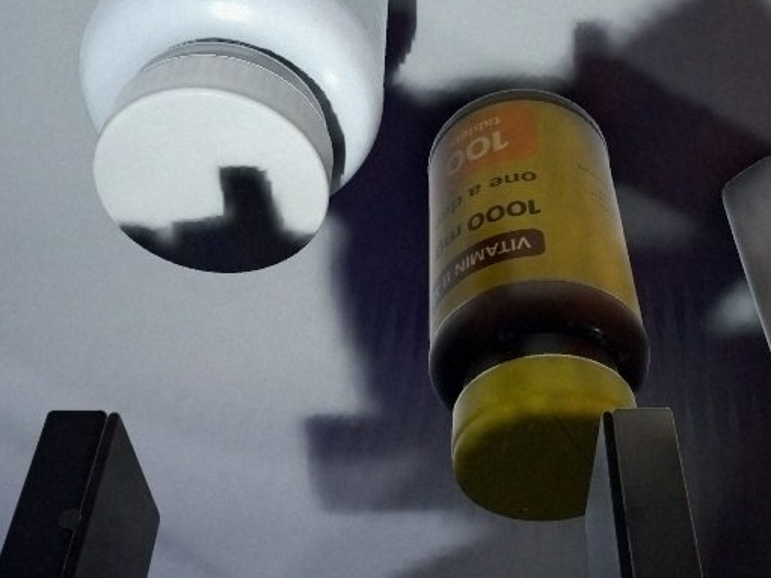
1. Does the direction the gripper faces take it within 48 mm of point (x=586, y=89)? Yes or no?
no
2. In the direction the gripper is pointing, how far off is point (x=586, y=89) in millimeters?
161 mm
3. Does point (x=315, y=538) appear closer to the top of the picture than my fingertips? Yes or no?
no
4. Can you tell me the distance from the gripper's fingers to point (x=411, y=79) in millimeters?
170 mm
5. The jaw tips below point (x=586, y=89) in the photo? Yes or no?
yes
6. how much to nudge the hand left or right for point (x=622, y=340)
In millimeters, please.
right 45 mm
